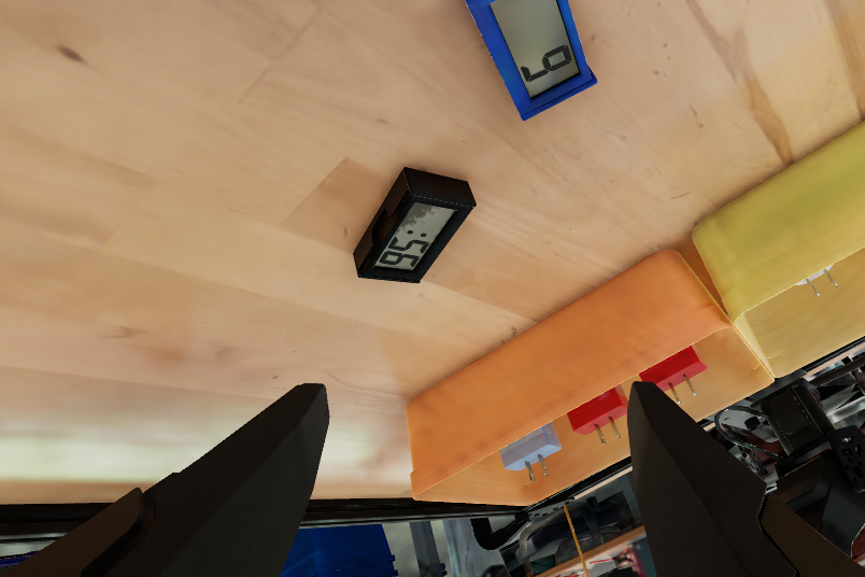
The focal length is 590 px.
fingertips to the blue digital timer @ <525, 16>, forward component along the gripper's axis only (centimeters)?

13.5

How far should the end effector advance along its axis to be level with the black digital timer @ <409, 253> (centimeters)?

15.7

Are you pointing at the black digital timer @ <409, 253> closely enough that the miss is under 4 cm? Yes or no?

no

